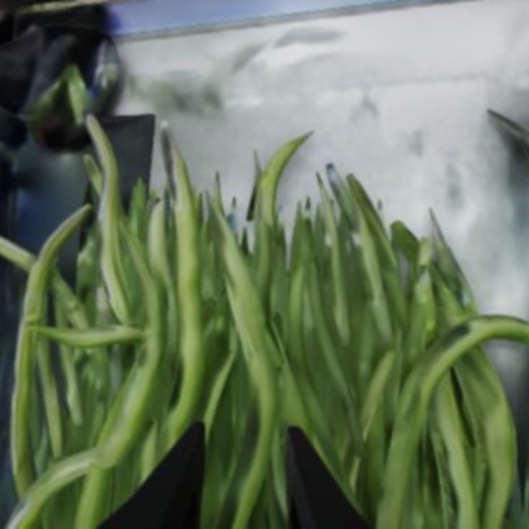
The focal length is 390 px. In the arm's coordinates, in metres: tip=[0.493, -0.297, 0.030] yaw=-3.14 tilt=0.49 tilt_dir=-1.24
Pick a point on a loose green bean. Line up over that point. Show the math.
Loose green bean: pixel (230, 515)
Going straight down, the gripper lands at: (260, 415)
Error right in the image ≈ -0.008 m
Error up in the image ≈ -0.029 m
Image right, in the arm's axes = (cos(yaw), sin(yaw)) = (cos(-3.14), sin(-3.14)) = (-1.000, -0.002)
Image up, in the arm's axes = (-sin(yaw), cos(yaw)) = (0.002, -1.000)
Move = error right · image right + error up · image up = -0.008 · (-1.000, -0.002) + (-0.029) · (0.002, -1.000) = (0.008, 0.029) m
New position = tip + move = (0.493, -0.297) + (0.008, 0.029) = (0.501, -0.268) m
Distance to move = √(0.008² + 0.029²) = 0.030 m
Lined up before moving (within 0.02 m)? 0.030 ≥ 0.02, so no
